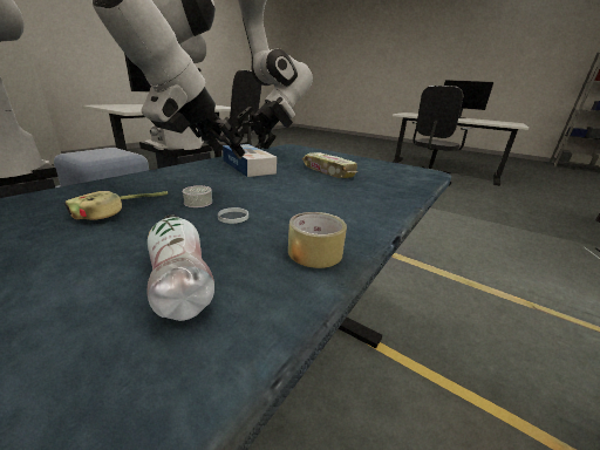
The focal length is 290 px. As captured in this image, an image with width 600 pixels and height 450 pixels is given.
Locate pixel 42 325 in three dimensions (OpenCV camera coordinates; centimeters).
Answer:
(-27.5, 10.7, 30.6)

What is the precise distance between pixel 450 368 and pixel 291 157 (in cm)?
107.6

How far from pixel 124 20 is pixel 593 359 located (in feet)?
6.51

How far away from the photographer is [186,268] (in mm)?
299

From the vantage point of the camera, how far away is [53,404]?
23.3 centimetres

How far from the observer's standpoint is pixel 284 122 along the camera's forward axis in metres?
0.94

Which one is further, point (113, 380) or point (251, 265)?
point (251, 265)

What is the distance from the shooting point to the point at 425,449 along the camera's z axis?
905mm

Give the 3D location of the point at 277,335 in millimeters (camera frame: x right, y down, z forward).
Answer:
(-25, 120, 311)

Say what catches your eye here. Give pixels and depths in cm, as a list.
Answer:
- yellow tape measure (77, 209): 51.4 cm
- snack package (329, 166): 88.5 cm

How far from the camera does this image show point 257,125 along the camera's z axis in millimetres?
970

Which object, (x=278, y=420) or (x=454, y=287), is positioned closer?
(x=278, y=420)

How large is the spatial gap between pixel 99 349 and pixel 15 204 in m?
0.50

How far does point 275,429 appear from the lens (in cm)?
93.2

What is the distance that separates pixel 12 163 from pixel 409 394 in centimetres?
138.6

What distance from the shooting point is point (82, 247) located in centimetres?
44.5

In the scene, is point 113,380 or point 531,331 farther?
point 531,331

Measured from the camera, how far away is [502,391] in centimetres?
109.9
